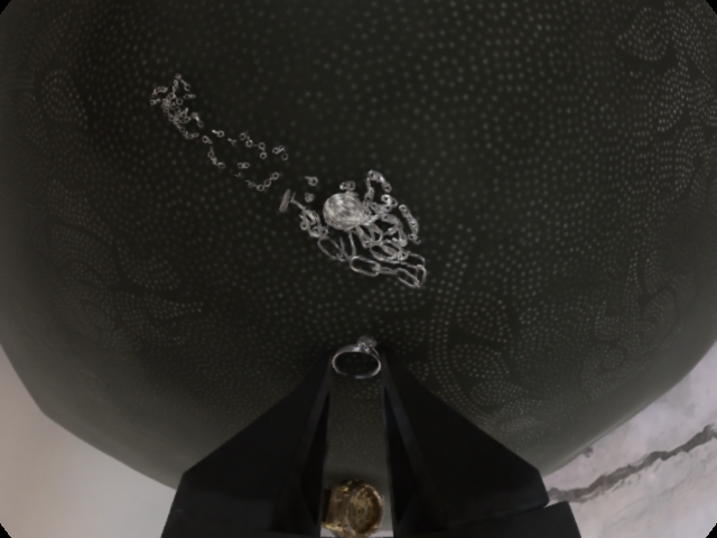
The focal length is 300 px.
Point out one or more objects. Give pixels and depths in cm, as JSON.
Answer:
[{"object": "ring", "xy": [363, 343], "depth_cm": 10.1}]

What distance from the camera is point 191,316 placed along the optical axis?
0.342 ft

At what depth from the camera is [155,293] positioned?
0.099 m

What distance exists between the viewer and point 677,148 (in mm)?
62

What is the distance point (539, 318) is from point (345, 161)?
9.1cm

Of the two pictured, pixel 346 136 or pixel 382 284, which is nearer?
pixel 346 136

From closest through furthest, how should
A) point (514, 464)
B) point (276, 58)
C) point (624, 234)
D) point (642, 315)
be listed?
1. point (514, 464)
2. point (276, 58)
3. point (624, 234)
4. point (642, 315)

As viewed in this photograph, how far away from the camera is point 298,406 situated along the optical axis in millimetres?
69

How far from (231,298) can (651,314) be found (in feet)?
0.639

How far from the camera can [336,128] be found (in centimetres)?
7.0

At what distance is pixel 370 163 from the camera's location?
0.074 meters

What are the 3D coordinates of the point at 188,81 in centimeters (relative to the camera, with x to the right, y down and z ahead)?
(-4.6, -5.1, 6.2)

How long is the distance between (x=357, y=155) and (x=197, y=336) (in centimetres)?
9.4

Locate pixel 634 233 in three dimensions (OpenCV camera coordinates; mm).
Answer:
(106, -14, 81)

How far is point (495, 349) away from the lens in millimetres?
110

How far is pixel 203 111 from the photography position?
0.219 ft

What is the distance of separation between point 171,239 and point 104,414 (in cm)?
21.4

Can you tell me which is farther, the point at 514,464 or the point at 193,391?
the point at 193,391
